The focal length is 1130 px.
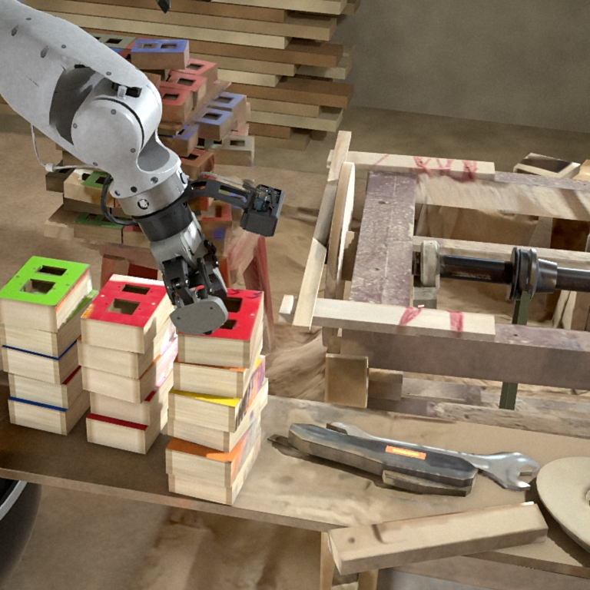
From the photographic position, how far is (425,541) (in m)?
1.28

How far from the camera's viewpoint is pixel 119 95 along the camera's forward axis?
112.8cm

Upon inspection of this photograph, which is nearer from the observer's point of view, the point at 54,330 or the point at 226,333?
the point at 226,333

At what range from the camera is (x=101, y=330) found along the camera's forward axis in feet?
4.45

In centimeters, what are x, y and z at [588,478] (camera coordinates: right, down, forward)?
(36.1, 22.5, 138.6)

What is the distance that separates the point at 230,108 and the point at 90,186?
35.1 centimetres

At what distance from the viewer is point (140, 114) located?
3.732 ft

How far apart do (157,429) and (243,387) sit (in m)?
0.22

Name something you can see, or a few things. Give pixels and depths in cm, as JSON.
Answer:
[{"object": "wooden offcut", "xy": [528, 521], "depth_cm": 131.8}, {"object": "black cylinder", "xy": [534, 270], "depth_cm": 180.7}, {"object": "green block", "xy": [28, 293], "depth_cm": 139.7}, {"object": "red-topped block", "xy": [149, 306], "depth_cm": 138.3}, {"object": "wooden block", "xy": [197, 375], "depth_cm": 128.2}]

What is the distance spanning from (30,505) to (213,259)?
1.10 meters

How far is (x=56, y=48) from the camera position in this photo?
1149 millimetres

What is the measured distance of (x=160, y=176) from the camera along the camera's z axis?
1.17 meters

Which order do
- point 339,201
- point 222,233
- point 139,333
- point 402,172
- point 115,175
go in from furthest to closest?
point 222,233 → point 402,172 → point 339,201 → point 139,333 → point 115,175

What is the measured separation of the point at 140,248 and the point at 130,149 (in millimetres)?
1375

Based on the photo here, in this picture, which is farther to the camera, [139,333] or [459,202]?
[459,202]

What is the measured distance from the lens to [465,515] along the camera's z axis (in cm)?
132.3

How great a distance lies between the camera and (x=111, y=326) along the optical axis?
1.35 metres

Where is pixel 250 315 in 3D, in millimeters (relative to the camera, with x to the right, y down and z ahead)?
(-51, 23, 1302)
